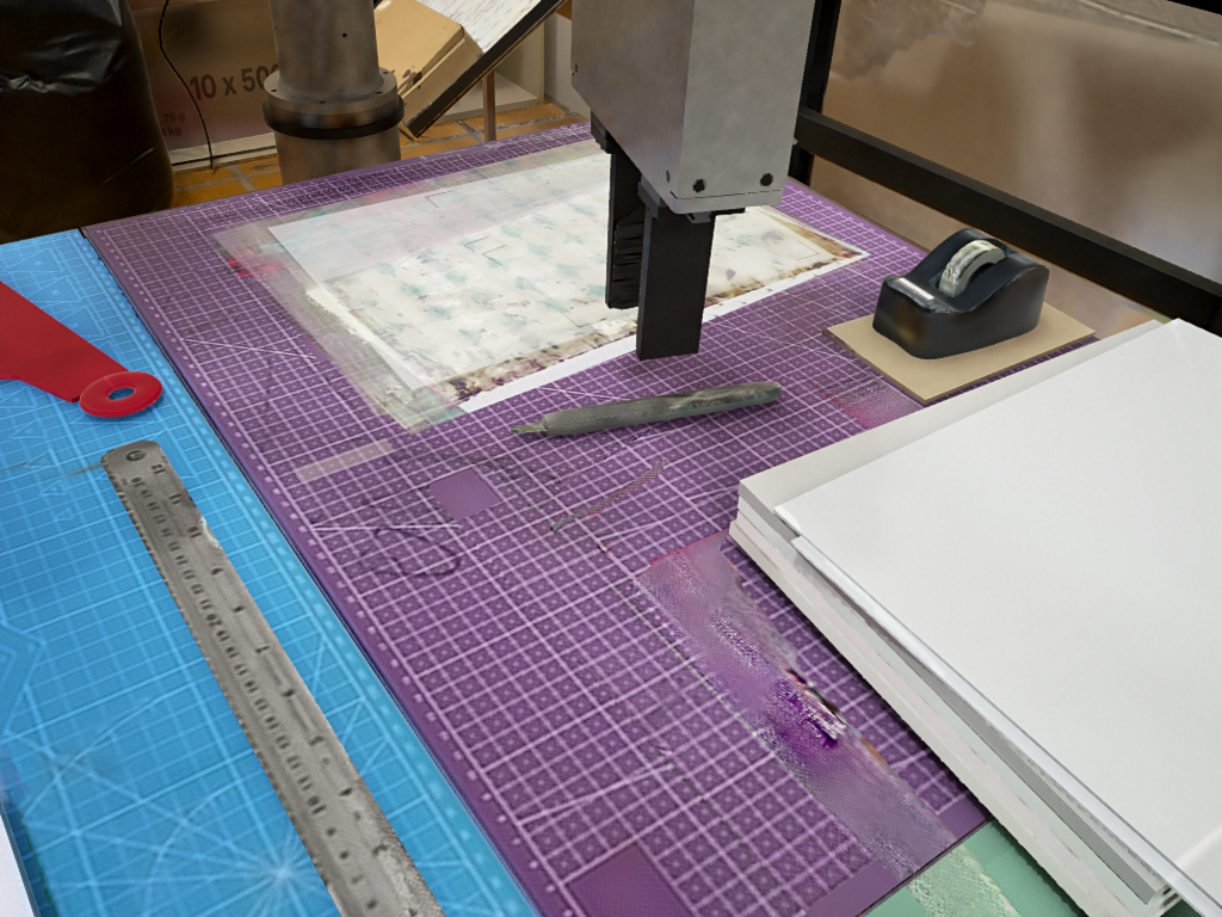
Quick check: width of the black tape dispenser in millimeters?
about 67 mm

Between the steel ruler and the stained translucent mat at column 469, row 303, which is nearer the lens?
the steel ruler

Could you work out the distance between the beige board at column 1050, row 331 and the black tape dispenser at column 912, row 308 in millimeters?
about 99 mm

